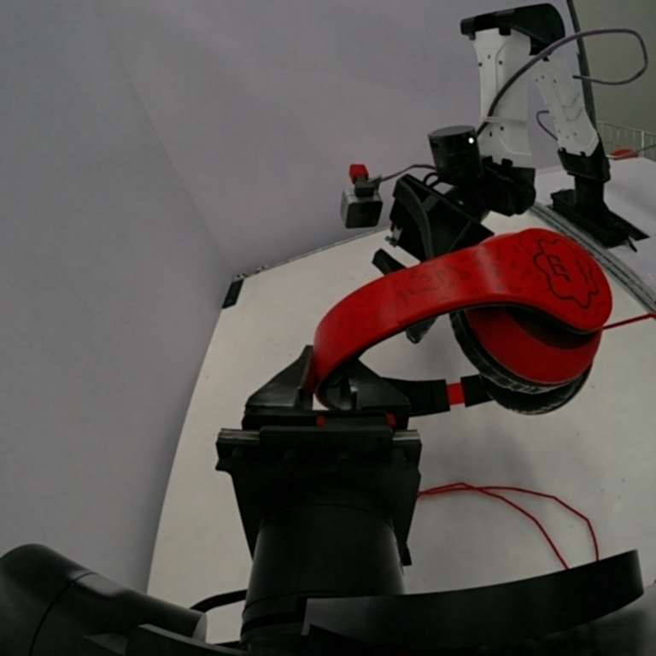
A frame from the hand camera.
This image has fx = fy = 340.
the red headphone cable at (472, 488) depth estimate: 26.8 cm
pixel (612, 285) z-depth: 37.2 cm
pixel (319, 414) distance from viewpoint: 13.1 cm
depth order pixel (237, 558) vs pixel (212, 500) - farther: Pixel (212, 500)
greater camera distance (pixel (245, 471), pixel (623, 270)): Pixel (623, 270)
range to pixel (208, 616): 24.2 cm
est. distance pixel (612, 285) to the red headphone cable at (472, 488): 37.4 cm
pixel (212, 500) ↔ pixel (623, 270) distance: 69.8 cm
